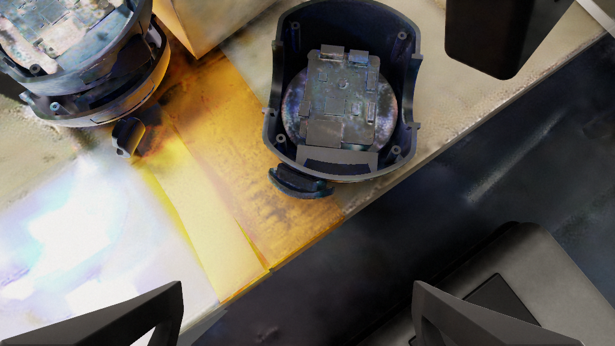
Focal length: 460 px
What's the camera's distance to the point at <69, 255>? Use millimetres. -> 254
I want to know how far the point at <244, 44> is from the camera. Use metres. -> 0.293
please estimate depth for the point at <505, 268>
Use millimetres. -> 810
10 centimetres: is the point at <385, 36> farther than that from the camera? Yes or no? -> Yes
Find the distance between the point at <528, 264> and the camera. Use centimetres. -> 81.2
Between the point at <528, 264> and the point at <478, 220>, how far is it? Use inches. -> 8.7
